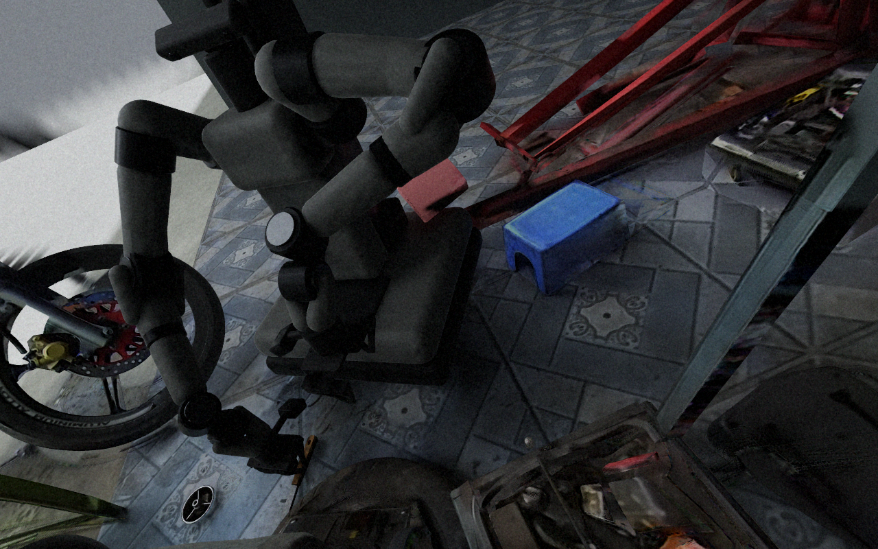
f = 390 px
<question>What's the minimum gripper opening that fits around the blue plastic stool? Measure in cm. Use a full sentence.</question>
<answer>The breadth of the blue plastic stool is about 21.5 centimeters.</answer>
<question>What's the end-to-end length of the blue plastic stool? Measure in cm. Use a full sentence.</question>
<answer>A ruler laid along the blue plastic stool would read about 31.0 centimeters.</answer>
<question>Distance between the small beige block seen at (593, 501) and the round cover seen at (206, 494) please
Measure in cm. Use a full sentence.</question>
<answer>The straight-line distance between the small beige block seen at (593, 501) and the round cover seen at (206, 494) is 83.5 centimeters.</answer>
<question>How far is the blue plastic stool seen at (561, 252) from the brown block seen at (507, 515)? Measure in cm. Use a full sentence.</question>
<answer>The actual distance between the blue plastic stool seen at (561, 252) and the brown block seen at (507, 515) is close to 60.4 centimeters.</answer>
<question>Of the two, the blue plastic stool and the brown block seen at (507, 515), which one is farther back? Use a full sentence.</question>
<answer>Of the pair the blue plastic stool and the brown block seen at (507, 515), the one farther out is the blue plastic stool.</answer>
